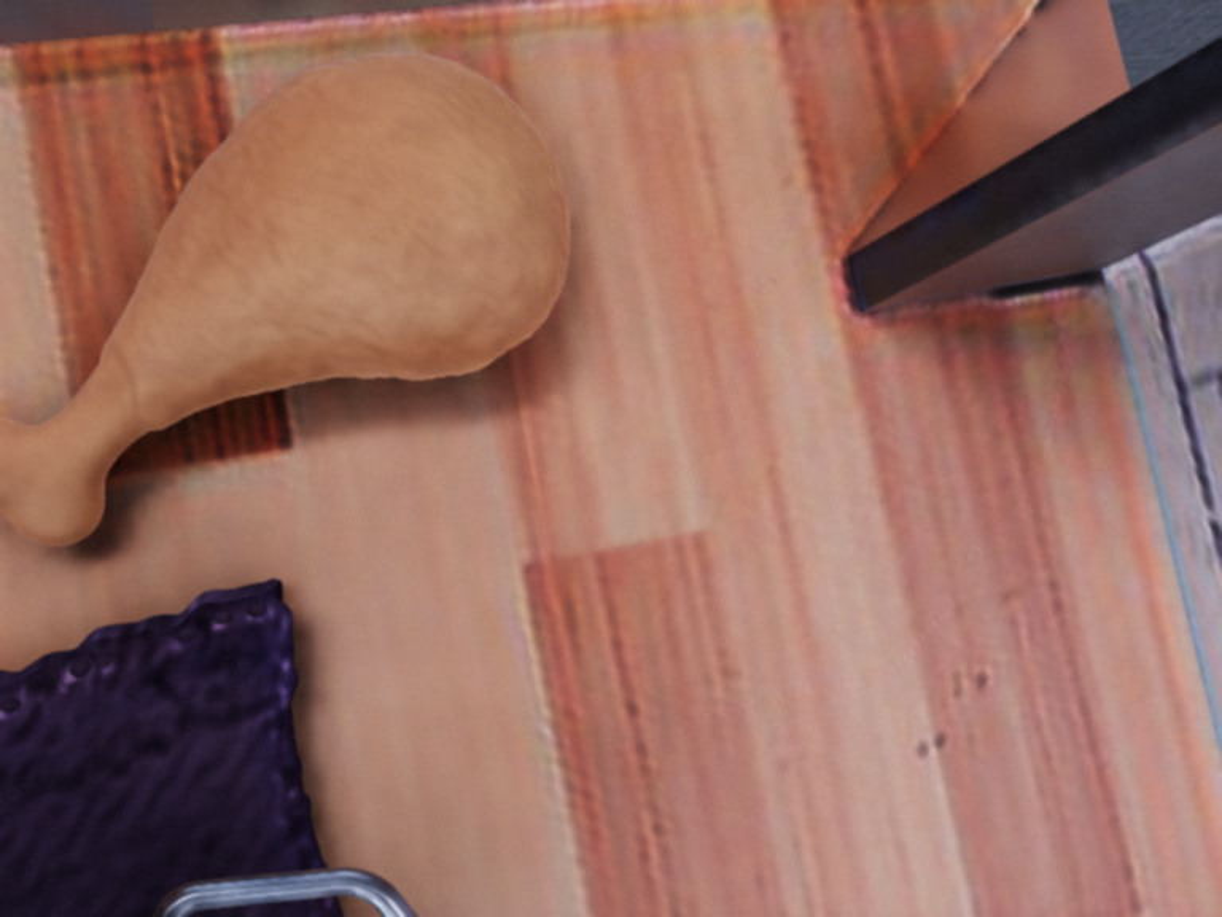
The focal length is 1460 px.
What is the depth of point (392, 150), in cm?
18.8
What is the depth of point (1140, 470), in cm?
24.8
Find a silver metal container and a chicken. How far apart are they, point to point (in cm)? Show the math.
Silver metal container: pixel (354, 881), depth ≈ 14.1 cm
Chicken: pixel (390, 217), depth ≈ 18.8 cm
Offset in the image plane ≈ 7.2 cm
Depth offset = 18.8 - 14.1 = 4.7 cm
Distance = √(offset in the image plane² + depth offset²) = √(7.2² + 4.7²) = 8.6 cm
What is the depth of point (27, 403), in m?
0.209
